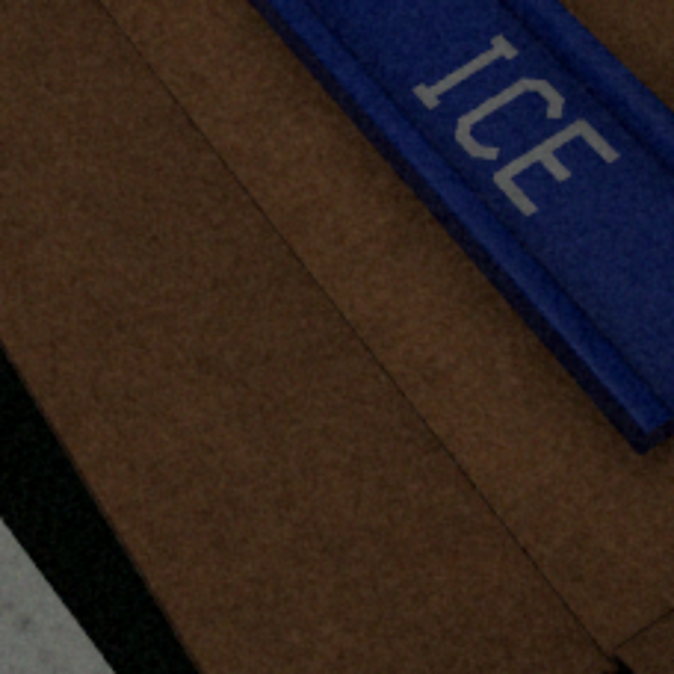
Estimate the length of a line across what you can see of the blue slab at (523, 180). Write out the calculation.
True size: about 6.4 cm
Edges: (455, 240), (641, 79)
Apparent size = sqrt((641 - 455)^2 + (240 - 79)^2) = 246 px
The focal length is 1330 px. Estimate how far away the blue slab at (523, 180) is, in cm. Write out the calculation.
Depth = focal length * true size / apparent size = 1330 * 6.4 / 246 = 34.6 cm
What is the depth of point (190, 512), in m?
0.30
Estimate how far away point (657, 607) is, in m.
0.31
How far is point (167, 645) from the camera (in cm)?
33.1
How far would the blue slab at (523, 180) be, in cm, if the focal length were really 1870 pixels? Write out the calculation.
Depth = focal length * true size / apparent size = 1870 * 6.4 / 246 = 48.7 cm
